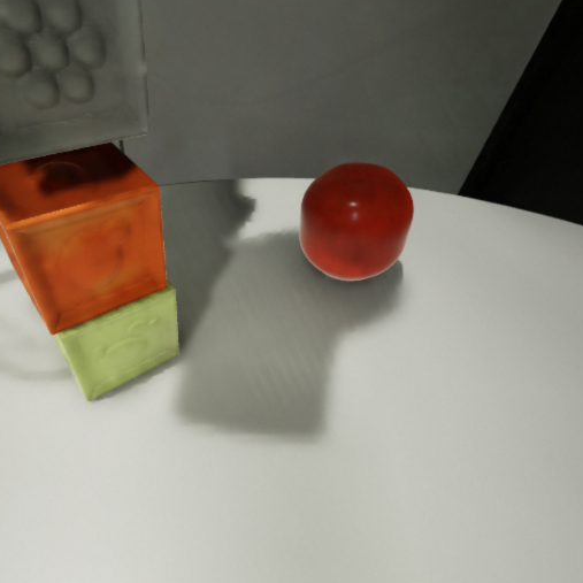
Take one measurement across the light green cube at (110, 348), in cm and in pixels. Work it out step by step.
Actual span ≈ 6.5 cm
Edges: (69, 369), (177, 315)
Span in pixels = √((177 − 69)² + (369 − 315)²) = 121 px
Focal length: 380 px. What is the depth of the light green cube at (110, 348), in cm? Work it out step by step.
Distance = focal length × actual span ÷ span in pixels = 380 × 6.5 ÷ 121 = 20.4 cm
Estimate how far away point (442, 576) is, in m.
0.157
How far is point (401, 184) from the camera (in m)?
0.237
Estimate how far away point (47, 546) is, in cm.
15.0
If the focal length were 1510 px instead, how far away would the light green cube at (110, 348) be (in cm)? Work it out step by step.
Distance = focal length × actual span ÷ span in pixels = 1510 × 6.5 ÷ 121 = 81.1 cm
